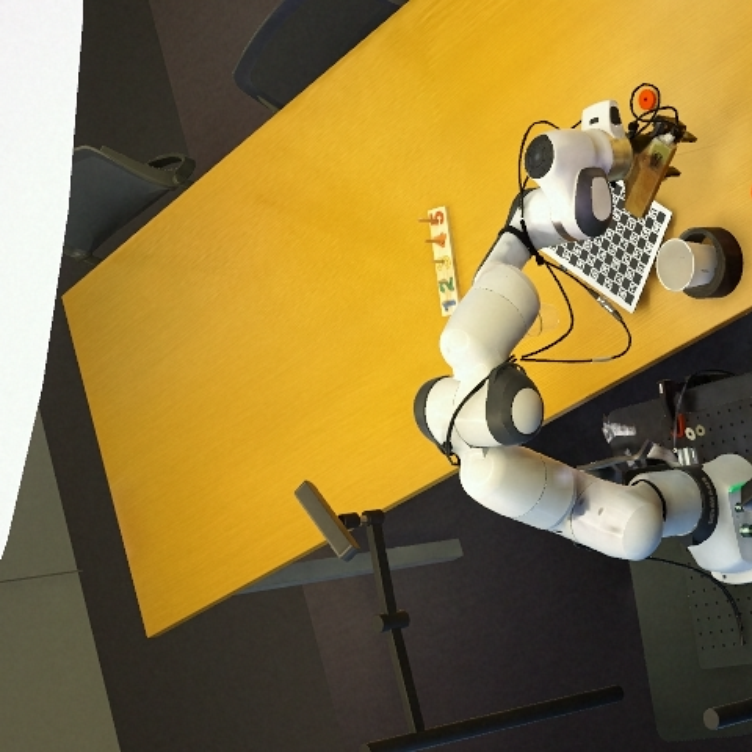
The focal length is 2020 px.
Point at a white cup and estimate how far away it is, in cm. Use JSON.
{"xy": [696, 257], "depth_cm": 339.5}
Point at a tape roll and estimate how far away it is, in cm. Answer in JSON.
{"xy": [732, 276], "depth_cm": 343.3}
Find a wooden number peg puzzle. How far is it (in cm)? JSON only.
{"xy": [447, 268], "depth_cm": 400.4}
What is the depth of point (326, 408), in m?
4.344
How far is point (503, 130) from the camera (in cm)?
387.4
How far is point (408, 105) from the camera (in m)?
4.082
